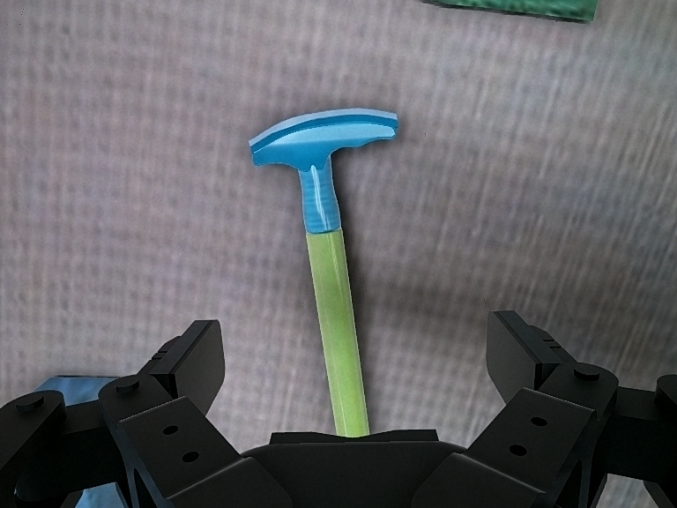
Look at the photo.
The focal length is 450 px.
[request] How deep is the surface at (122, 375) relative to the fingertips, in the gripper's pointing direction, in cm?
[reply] Around 10.4 cm.
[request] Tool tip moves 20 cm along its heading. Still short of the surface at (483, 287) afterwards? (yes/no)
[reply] No.
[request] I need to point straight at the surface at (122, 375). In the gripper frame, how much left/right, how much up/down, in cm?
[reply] 14.0 cm left, 7.6 cm down.
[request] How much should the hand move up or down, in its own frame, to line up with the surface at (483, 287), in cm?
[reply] 1.7 cm down.
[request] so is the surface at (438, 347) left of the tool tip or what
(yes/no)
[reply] No.
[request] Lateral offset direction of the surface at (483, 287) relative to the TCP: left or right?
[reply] Right.
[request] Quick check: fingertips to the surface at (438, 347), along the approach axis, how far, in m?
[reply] Around 0.102 m.
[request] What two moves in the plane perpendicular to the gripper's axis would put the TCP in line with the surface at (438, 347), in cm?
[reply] 5.1 cm right, 5.4 cm down.
